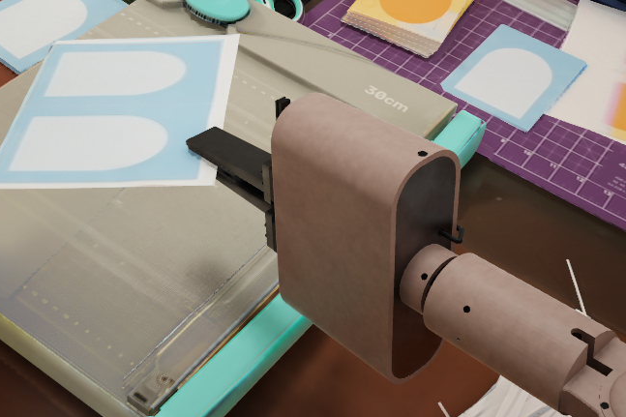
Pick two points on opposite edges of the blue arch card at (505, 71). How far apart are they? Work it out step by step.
Real size ≈ 9.5 cm
Opposite edges: (471, 54), (556, 97)
Size in pixels = sqrt((556 - 471)^2 + (97 - 54)^2) = 95 px
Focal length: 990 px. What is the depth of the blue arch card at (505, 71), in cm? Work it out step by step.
Depth = focal length * real size / size in pixels = 990 * 9.5 / 95 = 99.0 cm
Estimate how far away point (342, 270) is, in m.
0.55
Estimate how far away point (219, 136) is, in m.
0.65
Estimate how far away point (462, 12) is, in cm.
101.7
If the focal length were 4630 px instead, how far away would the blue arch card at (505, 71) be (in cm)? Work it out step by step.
Depth = focal length * real size / size in pixels = 4630 * 9.5 / 95 = 463.0 cm
